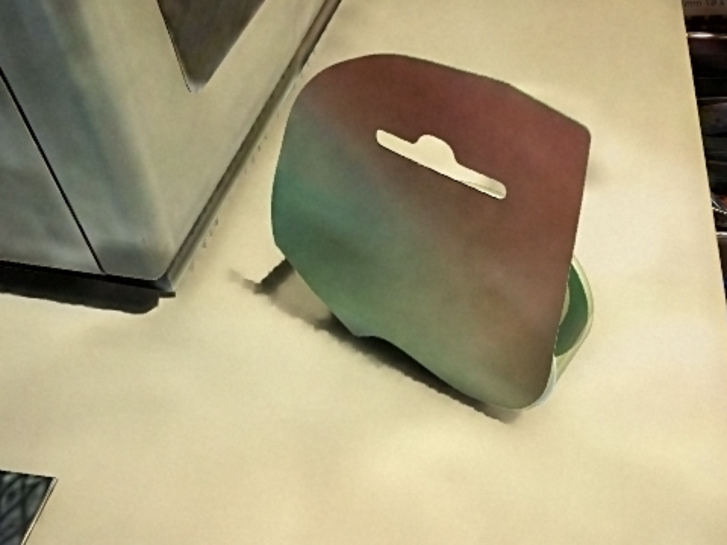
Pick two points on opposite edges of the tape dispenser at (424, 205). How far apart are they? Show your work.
Actual span ≈ 9.0 cm
Opposite edges: (284, 130), (592, 295)
Apparent span = √((592 - 284)² + (295 - 130)²) = 349 px
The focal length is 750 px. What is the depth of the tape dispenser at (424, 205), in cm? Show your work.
Depth = focal length × actual span / apparent span = 750 × 9.0 / 349 = 19.3 cm
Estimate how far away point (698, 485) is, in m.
0.195
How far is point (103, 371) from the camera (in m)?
0.247
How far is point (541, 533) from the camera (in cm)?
19.2
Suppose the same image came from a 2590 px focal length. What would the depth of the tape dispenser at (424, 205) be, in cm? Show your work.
Depth = focal length × actual span / apparent span = 2590 × 9.0 / 349 = 66.8 cm
